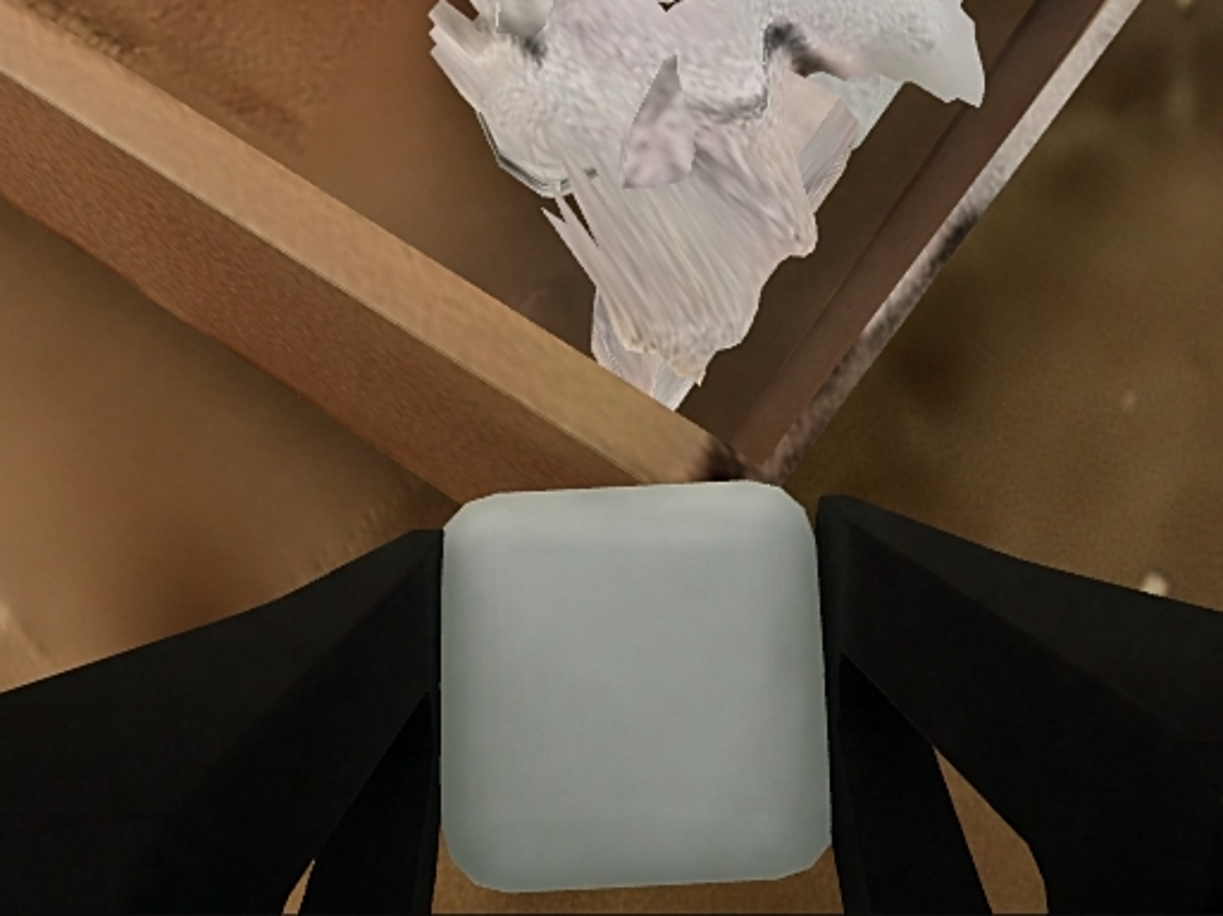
* **width of the white rounded block at pixel (697,702):** 29 mm
